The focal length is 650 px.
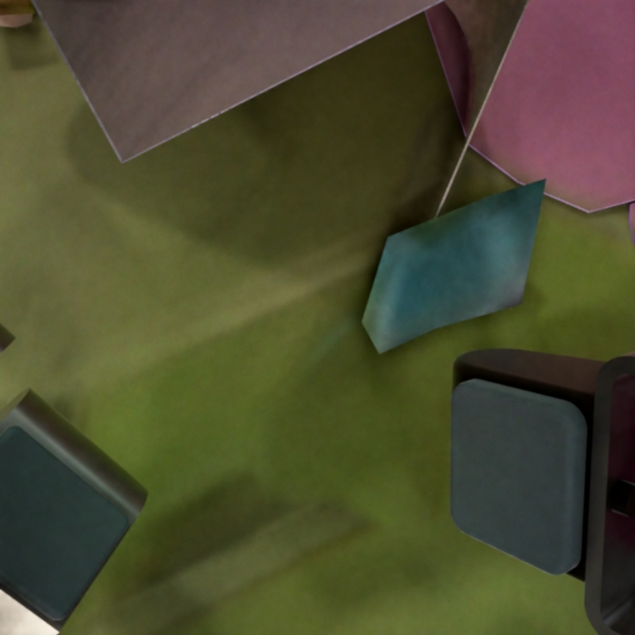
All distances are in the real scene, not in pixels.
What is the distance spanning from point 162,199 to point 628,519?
0.465ft

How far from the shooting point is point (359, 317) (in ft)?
0.570

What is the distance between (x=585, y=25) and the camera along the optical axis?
186mm

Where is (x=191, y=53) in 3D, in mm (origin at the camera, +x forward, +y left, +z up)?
(74, 14, 30)

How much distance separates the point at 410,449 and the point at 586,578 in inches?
3.55

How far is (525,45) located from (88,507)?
0.168m

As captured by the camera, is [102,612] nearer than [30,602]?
No

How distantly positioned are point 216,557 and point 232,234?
0.084m

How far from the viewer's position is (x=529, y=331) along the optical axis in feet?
0.566

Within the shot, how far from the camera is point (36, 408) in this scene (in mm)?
94

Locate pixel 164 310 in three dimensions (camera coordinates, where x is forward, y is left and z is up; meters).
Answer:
(0.175, 0.041, 0.002)

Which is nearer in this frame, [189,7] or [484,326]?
[189,7]

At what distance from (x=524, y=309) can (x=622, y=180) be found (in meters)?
0.045

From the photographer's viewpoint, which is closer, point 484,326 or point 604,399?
point 604,399

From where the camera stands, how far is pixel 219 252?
0.178 meters

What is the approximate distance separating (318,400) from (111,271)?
6.6 cm

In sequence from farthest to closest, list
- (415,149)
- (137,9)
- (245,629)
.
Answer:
(415,149)
(245,629)
(137,9)

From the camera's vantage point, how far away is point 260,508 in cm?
16.6

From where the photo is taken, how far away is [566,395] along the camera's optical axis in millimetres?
77

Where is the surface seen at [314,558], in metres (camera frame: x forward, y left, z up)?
(0.163, 0.001, -0.061)

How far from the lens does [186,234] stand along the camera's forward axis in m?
0.179

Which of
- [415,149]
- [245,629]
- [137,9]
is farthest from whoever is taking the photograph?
[415,149]

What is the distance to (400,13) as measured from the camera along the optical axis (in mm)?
73
